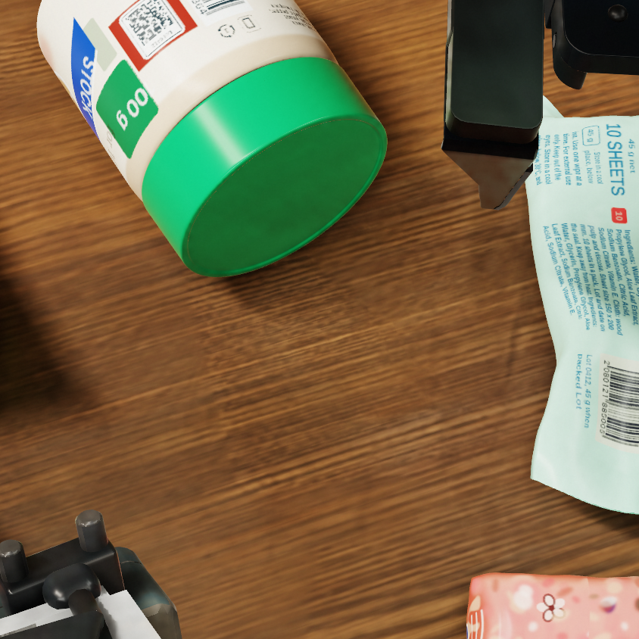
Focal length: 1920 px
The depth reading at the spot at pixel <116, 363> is 520 mm.
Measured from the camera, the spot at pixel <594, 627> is 465 mm away.
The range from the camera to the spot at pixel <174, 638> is 400 mm.
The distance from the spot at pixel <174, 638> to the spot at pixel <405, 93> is 221 mm.
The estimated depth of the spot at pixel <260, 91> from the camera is 485 mm.
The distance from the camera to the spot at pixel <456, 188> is 552 mm.
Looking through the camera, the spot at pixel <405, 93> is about 567 mm away.
